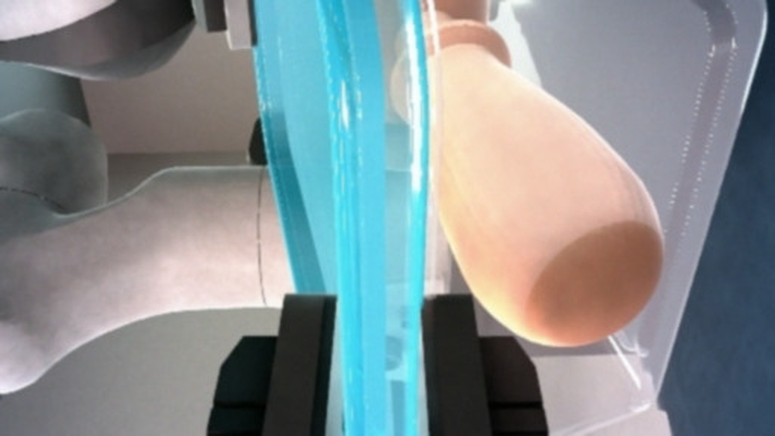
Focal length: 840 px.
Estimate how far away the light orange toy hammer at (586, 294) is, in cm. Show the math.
Real size ≈ 2.3 cm
Endpoints: (540, 342), (653, 228)
Size in the image = √((653 − 540)² + (342 − 228)²) = 161 px
Distance from the camera = focal length × real size ÷ size in the image = 840 × 2.3 ÷ 161 = 12.0 cm
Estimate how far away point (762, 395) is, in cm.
18.6
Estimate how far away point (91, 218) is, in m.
0.60
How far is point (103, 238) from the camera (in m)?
0.59
